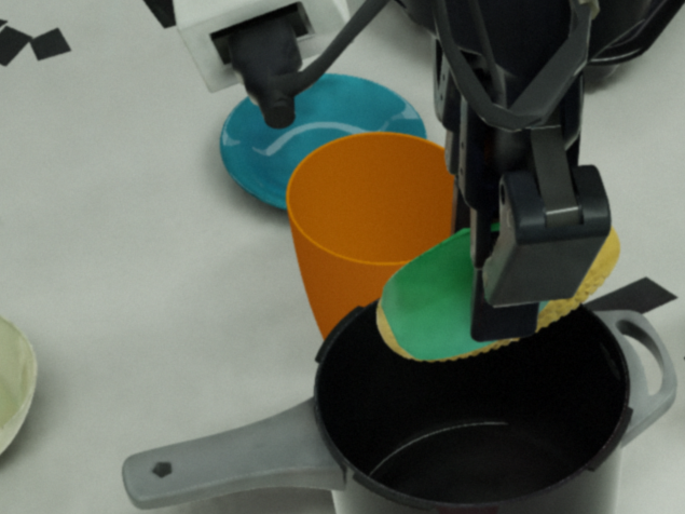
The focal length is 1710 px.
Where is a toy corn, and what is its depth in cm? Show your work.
Position in the image: (415, 301)
Edges: (414, 258), (459, 357)
Size in pixels = sqrt((459 - 414)**2 + (357 - 258)**2) = 109 px
Physical size ~ 3.6 cm
Depth = focal length * physical size / size in pixels = 1710 * 3.6 / 109 = 56.5 cm
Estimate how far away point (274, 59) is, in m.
0.38
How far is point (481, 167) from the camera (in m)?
0.51
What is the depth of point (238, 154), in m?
0.80
